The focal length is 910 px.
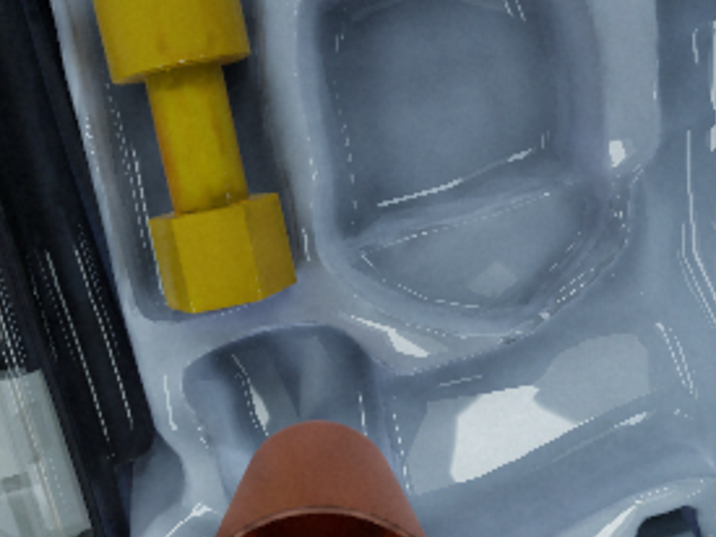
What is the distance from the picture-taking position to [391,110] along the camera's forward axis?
8.43 inches

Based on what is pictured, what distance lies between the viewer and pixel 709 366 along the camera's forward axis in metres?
0.232

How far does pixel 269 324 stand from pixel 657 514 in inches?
3.85

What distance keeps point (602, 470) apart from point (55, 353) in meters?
0.130

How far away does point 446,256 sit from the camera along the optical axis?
0.686ft

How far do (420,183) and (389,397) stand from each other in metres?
0.052

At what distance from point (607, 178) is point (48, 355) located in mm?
127

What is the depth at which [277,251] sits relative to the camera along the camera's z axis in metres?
0.186

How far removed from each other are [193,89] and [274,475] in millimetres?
77

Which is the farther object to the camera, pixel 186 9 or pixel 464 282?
pixel 464 282

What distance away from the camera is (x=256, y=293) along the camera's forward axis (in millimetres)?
179

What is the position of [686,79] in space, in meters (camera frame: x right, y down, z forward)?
(0.076, -0.045, 0.222)

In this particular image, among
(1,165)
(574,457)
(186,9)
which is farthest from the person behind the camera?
(574,457)

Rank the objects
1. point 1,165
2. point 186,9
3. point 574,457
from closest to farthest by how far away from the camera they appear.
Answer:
1. point 186,9
2. point 1,165
3. point 574,457

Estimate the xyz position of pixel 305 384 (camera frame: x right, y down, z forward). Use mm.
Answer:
(-14, 29, 230)

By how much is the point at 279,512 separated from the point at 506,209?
10.4 cm

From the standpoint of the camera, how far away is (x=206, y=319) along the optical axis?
0.198m

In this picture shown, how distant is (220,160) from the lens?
180 millimetres

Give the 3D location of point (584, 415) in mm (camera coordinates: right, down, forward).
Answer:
(54, 35, 228)

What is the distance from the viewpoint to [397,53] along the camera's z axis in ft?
0.695

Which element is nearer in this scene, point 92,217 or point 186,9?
point 186,9

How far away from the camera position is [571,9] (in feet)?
0.654
